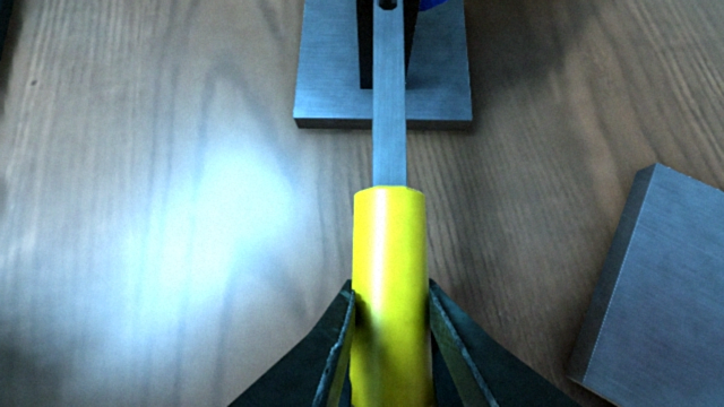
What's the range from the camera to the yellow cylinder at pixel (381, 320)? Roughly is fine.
About 0.08 m from the camera.
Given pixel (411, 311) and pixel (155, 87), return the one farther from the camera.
Pixel (155, 87) is deeper.
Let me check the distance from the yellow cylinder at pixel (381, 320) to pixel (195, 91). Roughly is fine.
I'd say 0.21 m.
